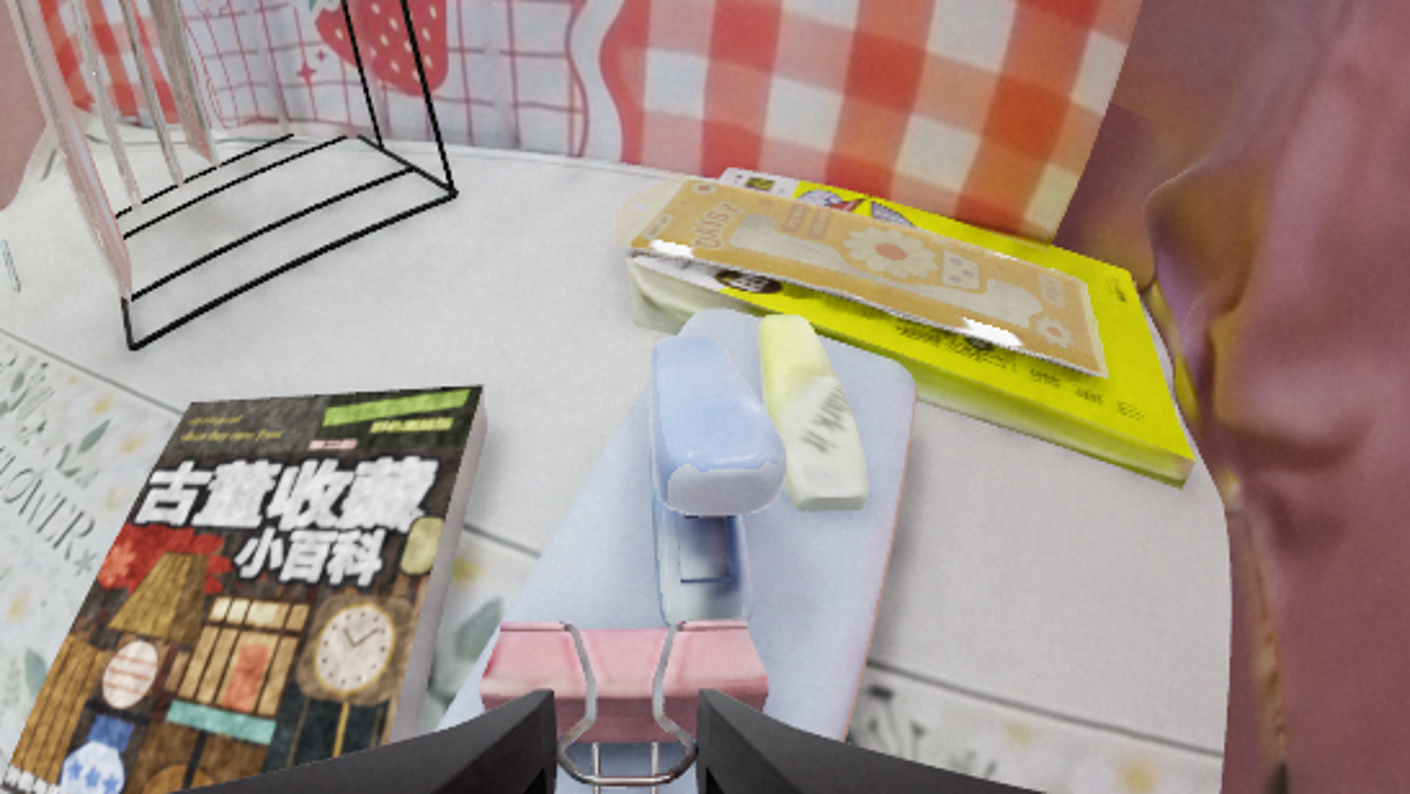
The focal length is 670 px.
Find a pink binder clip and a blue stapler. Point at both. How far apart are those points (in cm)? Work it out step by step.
Pink binder clip: pixel (558, 658), depth ~ 13.1 cm
Blue stapler: pixel (712, 442), depth ~ 12.4 cm
Gap in the image plane ~ 5.2 cm
Depth gap = 13.1 - 12.4 = 0.7 cm
Straight-line distance = sqrt(gap in the image plane**2 + depth gap**2) = sqrt(5.2**2 + 0.7**2) = 5.2 cm
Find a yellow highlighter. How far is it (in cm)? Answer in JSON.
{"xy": [831, 442], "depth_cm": 18.5}
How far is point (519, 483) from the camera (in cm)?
22.7
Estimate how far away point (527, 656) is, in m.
0.132
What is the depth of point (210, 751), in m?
0.146
